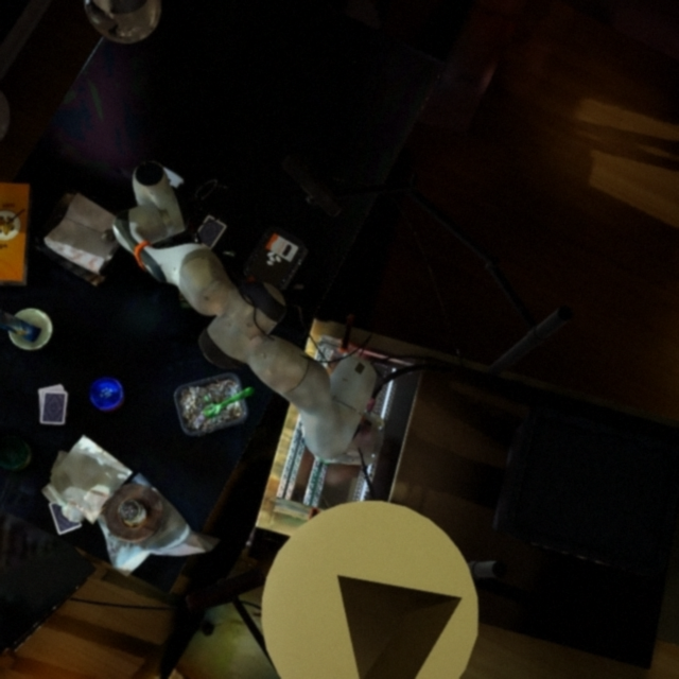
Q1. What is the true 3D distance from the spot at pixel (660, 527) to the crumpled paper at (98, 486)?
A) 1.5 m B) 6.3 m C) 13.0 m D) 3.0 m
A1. A

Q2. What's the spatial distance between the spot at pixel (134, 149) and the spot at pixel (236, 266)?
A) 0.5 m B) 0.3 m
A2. A

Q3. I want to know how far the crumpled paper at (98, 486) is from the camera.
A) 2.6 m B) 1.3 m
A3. A

